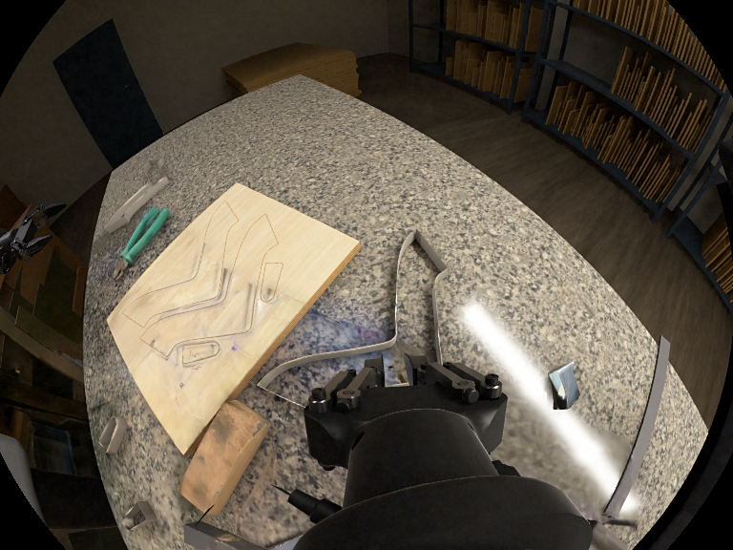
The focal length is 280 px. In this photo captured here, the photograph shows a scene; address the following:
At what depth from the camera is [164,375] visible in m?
0.261

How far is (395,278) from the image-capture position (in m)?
0.330

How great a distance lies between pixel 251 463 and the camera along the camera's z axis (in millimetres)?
224

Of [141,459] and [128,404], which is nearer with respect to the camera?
[141,459]

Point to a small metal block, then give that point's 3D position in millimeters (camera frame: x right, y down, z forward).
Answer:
[567,379], at (206, 107, 222)

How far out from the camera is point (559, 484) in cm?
18.2

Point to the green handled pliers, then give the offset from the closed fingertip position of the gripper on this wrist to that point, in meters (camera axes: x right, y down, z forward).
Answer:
[133, 249], offset (-0.440, -0.114, 0.153)

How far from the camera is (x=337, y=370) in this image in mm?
276

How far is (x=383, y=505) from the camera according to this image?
0.116 feet

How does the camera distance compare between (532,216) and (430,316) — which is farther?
(532,216)

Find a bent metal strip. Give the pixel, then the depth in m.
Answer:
[109,432], 0.220 m

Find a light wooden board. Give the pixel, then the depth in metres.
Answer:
(238, 304), 0.308 metres

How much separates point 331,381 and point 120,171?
99.6 centimetres

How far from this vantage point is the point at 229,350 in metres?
0.276

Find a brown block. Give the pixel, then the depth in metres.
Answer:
(209, 473), 0.191 metres

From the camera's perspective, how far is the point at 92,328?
0.317m

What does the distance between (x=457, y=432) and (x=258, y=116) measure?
800mm

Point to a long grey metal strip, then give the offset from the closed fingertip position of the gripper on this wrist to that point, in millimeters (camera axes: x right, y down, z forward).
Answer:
(651,401), offset (341, 93, -30)

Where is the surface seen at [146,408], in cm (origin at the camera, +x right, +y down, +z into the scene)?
(-28.1, 17.0, 25.2)

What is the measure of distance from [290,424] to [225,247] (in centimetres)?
24.9

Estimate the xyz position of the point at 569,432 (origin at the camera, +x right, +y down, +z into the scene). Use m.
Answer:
(0.216, 0.168, 0.211)

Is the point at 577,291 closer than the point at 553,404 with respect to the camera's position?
No

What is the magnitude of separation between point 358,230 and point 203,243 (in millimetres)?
231
